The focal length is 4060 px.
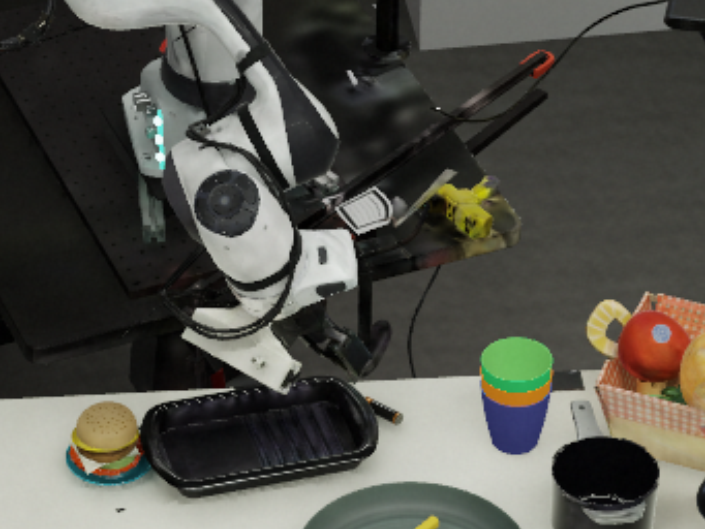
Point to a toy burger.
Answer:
[106,434]

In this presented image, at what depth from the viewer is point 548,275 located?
5.96 meters

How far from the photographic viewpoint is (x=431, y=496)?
14.272ft

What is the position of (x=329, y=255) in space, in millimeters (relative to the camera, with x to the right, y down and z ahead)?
(-23, -10, 4175)

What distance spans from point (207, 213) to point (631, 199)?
212.0cm

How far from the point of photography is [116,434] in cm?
437.2

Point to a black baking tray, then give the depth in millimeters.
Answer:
[209, 443], 4454 millimeters

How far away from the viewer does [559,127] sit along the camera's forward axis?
20.523 ft

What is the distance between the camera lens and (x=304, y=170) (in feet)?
13.59

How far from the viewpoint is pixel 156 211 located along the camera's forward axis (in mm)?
4665

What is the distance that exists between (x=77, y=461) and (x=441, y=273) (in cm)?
163.2

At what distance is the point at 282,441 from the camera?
4.46 m

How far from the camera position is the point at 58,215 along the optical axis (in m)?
4.72

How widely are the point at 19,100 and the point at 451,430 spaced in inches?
29.66

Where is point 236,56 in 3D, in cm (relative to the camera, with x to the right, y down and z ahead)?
(-11.8, -21.2, 414.3)
